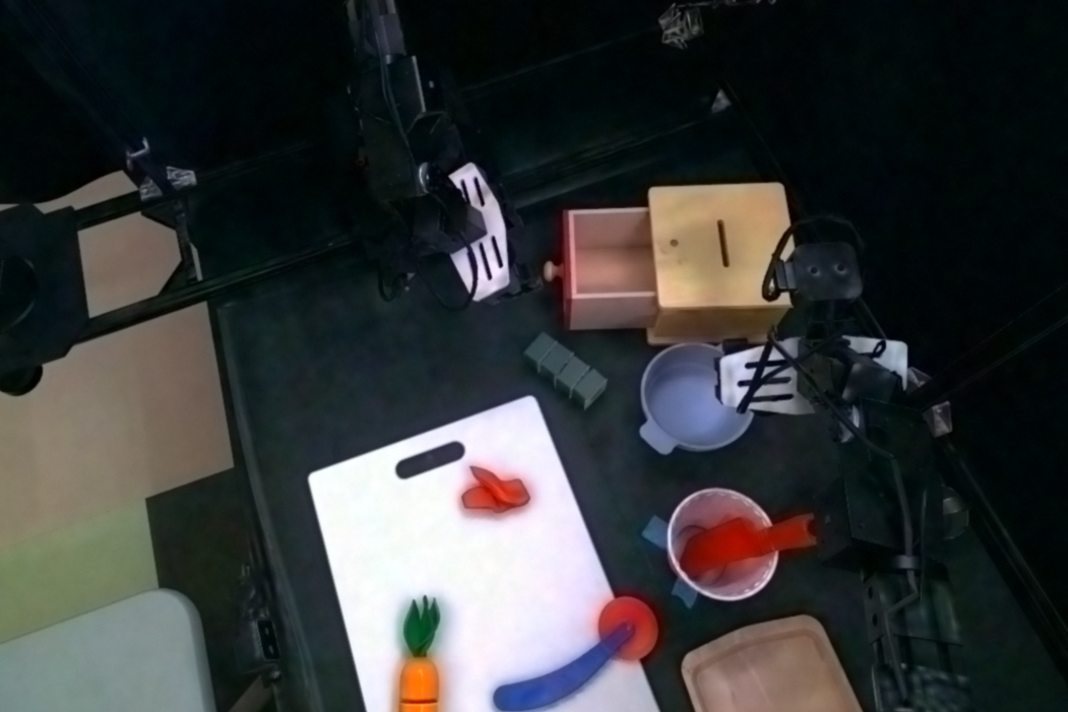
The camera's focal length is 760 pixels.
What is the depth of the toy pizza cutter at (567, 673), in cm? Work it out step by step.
Physical span ~ 16.2 cm
Opposite edges: (521, 710), (651, 610)
Span in pixels = sqrt((651 - 521)**2 + (710 - 610)**2) = 164 px
Distance = focal length * physical span / span in pixels = 760 * 16.2 / 164 = 75.1 cm
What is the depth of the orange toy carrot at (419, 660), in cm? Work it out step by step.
Physical span ~ 8.2 cm
Opposite edges: (419, 613), (419, 701)
Span in pixels = 701 - 613 = 88 px
Distance = focal length * physical span / span in pixels = 760 * 8.2 / 88 = 70.8 cm
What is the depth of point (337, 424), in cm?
88.8
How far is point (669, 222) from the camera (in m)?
0.838
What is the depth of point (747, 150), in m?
0.991
